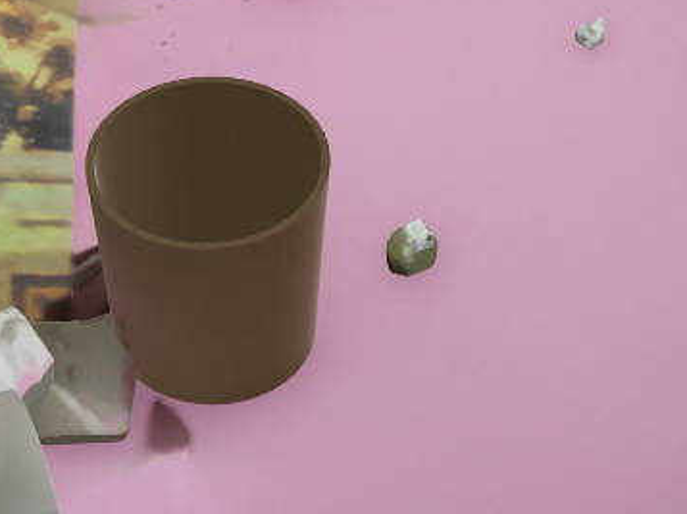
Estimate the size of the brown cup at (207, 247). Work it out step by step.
True size: about 11.4 cm
Opposite edges: (207, 77), (207, 404)
Size in the image = 404 - 77 = 327 px
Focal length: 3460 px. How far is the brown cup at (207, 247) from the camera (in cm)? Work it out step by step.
Depth = focal length * true size / size in the image = 3460 * 11.4 / 327 = 120.6 cm
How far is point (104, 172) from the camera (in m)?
1.203
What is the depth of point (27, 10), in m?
1.365
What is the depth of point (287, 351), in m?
1.211
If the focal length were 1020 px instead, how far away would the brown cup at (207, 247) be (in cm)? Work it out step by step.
Depth = focal length * true size / size in the image = 1020 * 11.4 / 327 = 35.6 cm
